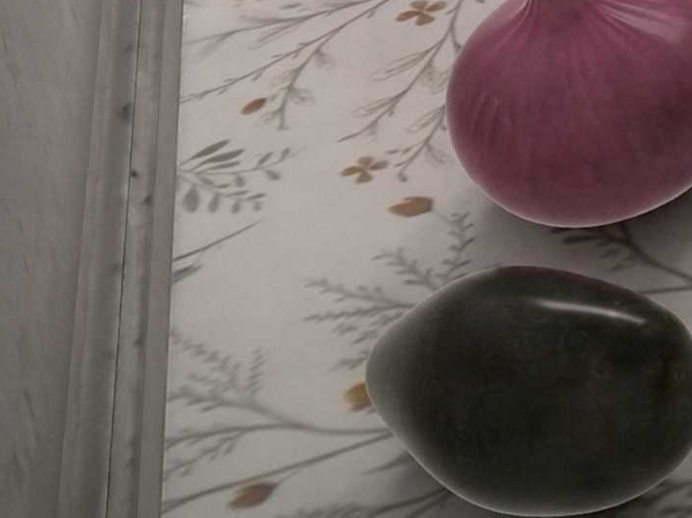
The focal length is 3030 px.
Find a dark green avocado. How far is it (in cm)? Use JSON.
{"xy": [510, 390], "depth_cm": 65.2}
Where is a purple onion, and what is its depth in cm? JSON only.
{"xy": [648, 75], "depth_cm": 74.3}
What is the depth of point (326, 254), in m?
0.798
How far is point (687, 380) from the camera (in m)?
0.656
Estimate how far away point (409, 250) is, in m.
0.789
